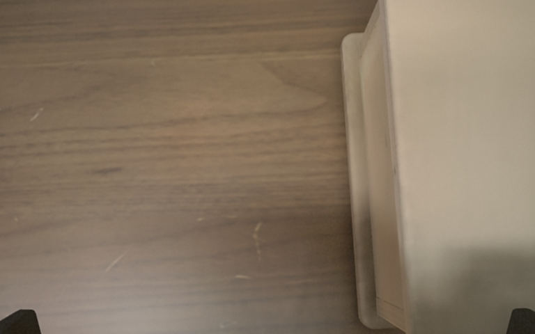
Prompt: To get my fingers lined up with point (371, 223), which way and how far do I move sideways?
Response: Right 50mm.

Prompt: The gripper must shift which way to line up with point (315, 145), left or right?
Response: Right.

Prompt: Need to know: does aligning with point (21, 305) require a leftward move of the jaws? Write 1 for yes and 0 for no.
Response: 1

Prompt: Along the approach direction, how far must the gripper still advance to reach point (371, 223)?
Response: 138mm.

